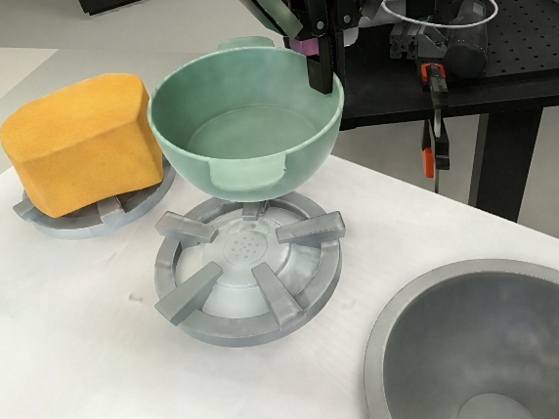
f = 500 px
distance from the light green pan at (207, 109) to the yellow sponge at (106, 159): 85 mm.
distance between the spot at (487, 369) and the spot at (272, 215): 180 mm.
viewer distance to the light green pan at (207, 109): 354 mm.
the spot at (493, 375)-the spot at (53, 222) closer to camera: The spot at (493, 375).
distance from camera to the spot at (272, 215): 374 mm.
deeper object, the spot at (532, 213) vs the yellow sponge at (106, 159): The spot at (532, 213).
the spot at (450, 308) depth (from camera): 336 mm.
